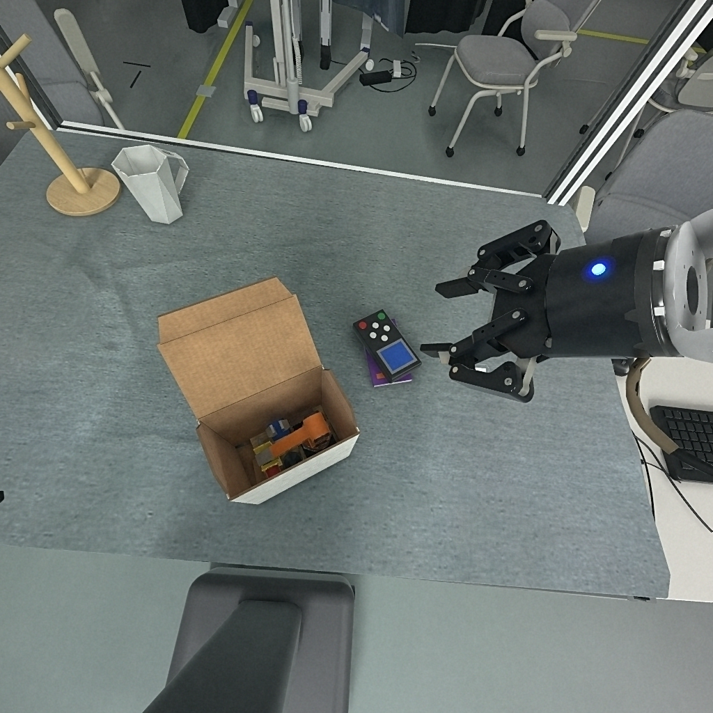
What distance separates the white cup at (162, 196) from the camera (millimeters)? Use a full sentence. -> The depth of the white cup at (162, 196) is 556 mm.
From the white cup at (162, 196), how far is the box at (223, 358) (millimeters)? Use a full sentence. -> distance from the white cup at (162, 196) to the box at (223, 358) is roughly 414 mm
Could you estimate how far the controller at (392, 348) is from the camera (millimeters)? Use a full sentence. -> The estimated depth of the controller at (392, 348) from the camera is 511 mm.
How far into the scene is point (65, 330), counting from the camera (millimeters)? Use a full sentence. -> The camera's distance to point (65, 330) comes out to 501 mm.
The controller at (392, 348) to the wooden storage rack at (95, 192), how far (millimeters)? Use a full sentence. -> The Euclidean distance from the controller at (392, 348) to the wooden storage rack at (95, 192) measures 623 mm.
